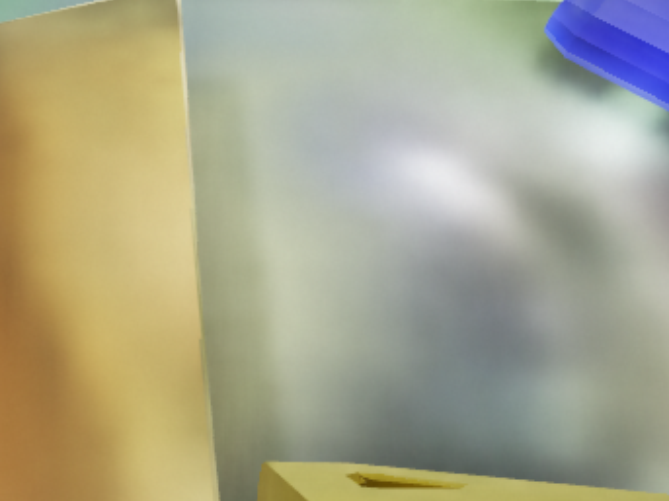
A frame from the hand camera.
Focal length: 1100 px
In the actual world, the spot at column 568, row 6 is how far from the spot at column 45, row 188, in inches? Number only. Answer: 2
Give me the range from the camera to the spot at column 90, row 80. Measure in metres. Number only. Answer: 0.09
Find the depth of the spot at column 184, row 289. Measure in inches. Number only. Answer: 3
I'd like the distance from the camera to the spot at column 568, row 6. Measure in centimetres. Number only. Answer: 10
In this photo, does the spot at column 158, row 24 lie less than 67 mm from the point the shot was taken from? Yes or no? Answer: No
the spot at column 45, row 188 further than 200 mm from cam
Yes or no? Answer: No
